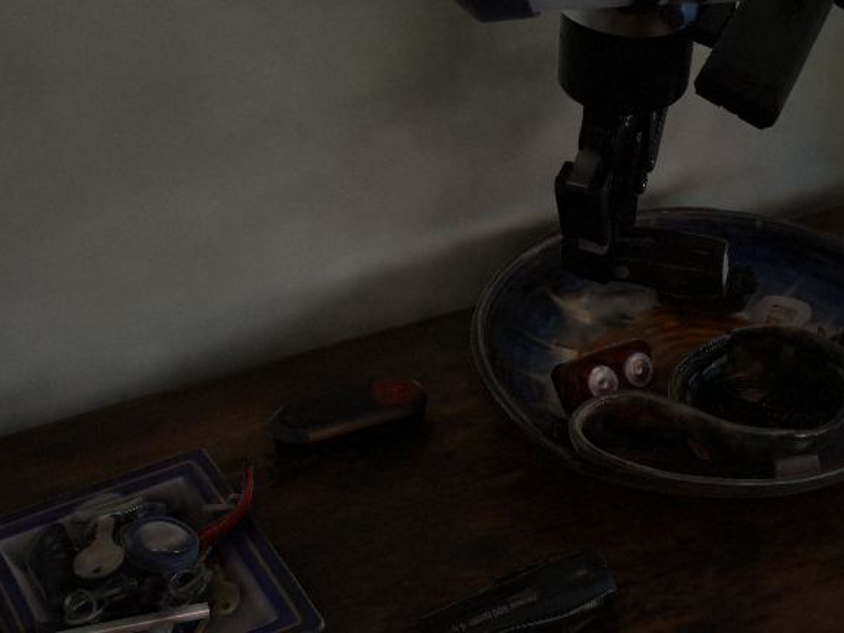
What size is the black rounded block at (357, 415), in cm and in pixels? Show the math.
True span ≈ 9.6 cm
Edge pixels: (272, 443), (426, 393)
Apparent span = √((426 - 272)² + (443 - 393)²) = 162 px
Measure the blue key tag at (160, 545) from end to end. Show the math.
True span ≈ 3.8 cm
Edge pixels: (134, 521), (186, 568)
Apparent span = √((186 - 134)² + (568 - 521)²) = 70 px
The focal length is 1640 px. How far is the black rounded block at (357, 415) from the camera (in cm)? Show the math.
Distance = focal length × true span / apparent span = 1640 × 9.6 / 162 = 97.2 cm
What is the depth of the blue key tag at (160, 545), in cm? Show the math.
Distance = focal length × true span / apparent span = 1640 × 3.8 / 70 = 89.0 cm
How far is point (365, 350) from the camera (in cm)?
105.5
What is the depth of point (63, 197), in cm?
93.1
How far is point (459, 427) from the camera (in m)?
0.988
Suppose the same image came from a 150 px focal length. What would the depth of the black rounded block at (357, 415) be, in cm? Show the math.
Distance = focal length × true span / apparent span = 150 × 9.6 / 162 = 8.9 cm
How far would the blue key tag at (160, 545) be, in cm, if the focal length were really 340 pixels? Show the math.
Distance = focal length × true span / apparent span = 340 × 3.8 / 70 = 18.5 cm
